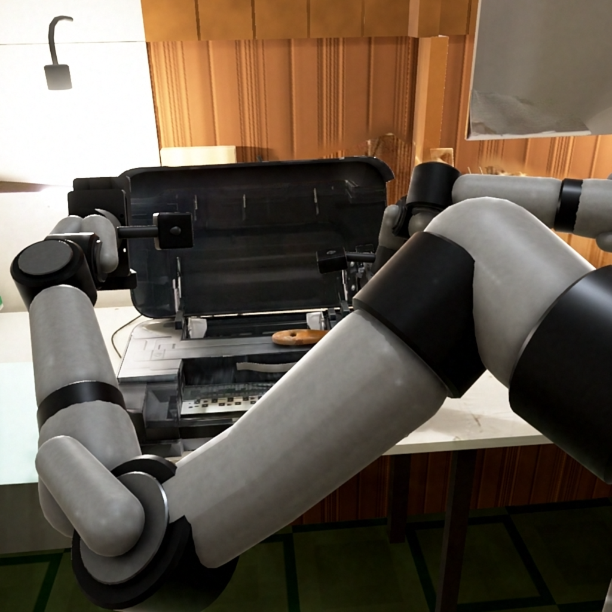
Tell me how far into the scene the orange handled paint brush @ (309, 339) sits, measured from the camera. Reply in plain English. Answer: I'd say 93.7 cm.
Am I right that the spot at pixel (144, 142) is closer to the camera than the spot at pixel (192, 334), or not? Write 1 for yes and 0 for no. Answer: 0
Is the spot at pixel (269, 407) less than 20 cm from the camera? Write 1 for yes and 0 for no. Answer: 0
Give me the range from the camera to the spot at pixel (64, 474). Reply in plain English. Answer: The depth is 37.5 cm.
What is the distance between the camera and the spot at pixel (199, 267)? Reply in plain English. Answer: Around 103.6 cm.
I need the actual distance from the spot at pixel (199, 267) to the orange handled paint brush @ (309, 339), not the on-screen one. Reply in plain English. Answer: Somewhere around 23.8 cm.
